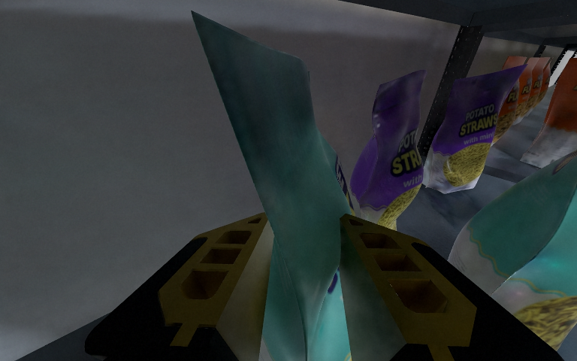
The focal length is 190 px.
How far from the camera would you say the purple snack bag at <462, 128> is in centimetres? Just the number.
41.1

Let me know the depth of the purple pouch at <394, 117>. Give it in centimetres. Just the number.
19.5

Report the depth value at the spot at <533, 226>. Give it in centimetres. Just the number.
15.3

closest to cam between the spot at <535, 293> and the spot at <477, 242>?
spot at <535, 293>

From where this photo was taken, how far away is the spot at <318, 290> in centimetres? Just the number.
7.2

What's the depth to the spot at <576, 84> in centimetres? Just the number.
48.1

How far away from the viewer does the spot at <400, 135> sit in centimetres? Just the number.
21.2

